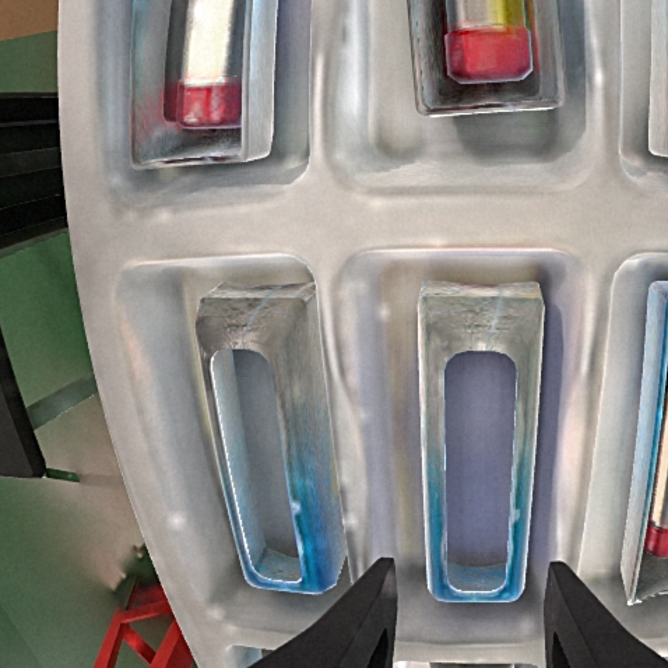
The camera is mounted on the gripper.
Q: Which is nearer in depth, the point at (461, 313) or the point at (199, 534)?
A: When the point at (461, 313) and the point at (199, 534) are compared by distance to the camera, the closer is the point at (461, 313).
Q: What is the true 3D distance from the point at (450, 122) to the plastic case seen at (439, 313)? A rough figure will do.
A: The distance separating the point at (450, 122) and the plastic case seen at (439, 313) is roughly 4 centimetres.
Q: Estimate the extra distance from the camera to the point at (175, 538) compared with the point at (324, 157). A rough figure will do.
A: The difference in camera distance, the point at (175, 538) minus the point at (324, 157), is 4 centimetres.
Q: Please estimate how far the point at (199, 534) lies from the point at (572, 222). A rough figure will do.
A: distance from the point at (199, 534) to the point at (572, 222) is roughly 12 centimetres
Q: is the plastic case seen at (439, 313) further away than 4 centimetres from cam
Yes or no?
A: Yes
Q: Report the depth value at the point at (480, 361). A rough figure will do.
A: The point at (480, 361) has a depth from the camera of 13 centimetres.
